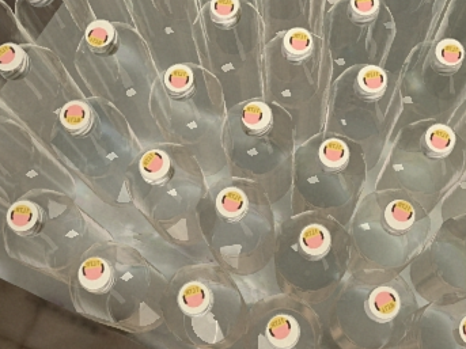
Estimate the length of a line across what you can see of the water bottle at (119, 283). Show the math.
Real span ≈ 6.8 cm
Opposite edges: (107, 324), (131, 247)
Span in the image = √((131 − 107)² + (324 − 247)²) = 81 px
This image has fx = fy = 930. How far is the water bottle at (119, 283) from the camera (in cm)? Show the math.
Depth = focal length × real span ÷ span in the image = 930 × 6.8 ÷ 81 = 78.1 cm
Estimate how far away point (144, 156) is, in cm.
78.3
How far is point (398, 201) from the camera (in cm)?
78.2
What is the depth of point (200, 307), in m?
0.747
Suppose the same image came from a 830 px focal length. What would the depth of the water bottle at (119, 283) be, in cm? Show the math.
Depth = focal length × real span ÷ span in the image = 830 × 6.8 ÷ 81 = 69.7 cm
